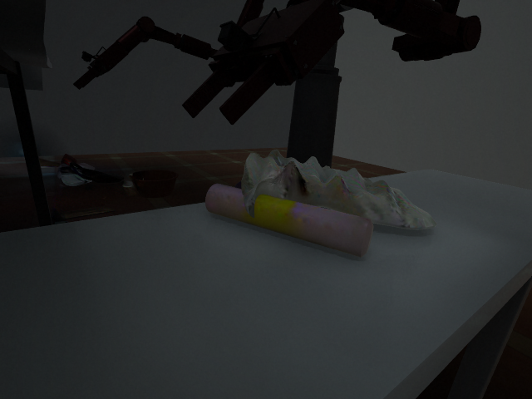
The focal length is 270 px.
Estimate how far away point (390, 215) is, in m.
0.25
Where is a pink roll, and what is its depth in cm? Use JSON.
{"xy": [288, 218], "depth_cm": 22.6}
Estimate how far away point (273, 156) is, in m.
0.32
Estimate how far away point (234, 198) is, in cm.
25.2
